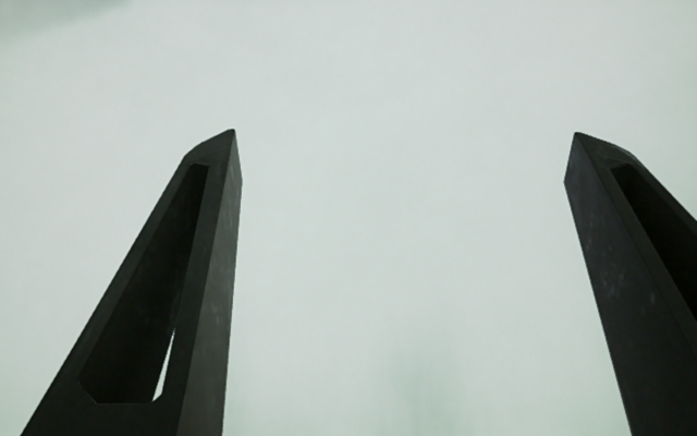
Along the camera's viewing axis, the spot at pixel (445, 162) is 26 cm out.
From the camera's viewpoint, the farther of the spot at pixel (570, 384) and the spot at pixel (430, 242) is the spot at pixel (430, 242).
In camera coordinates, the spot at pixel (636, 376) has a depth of 10 cm.
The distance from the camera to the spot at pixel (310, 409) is 23 cm.
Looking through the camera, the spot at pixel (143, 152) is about 31 cm away.
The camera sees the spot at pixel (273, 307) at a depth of 25 cm.
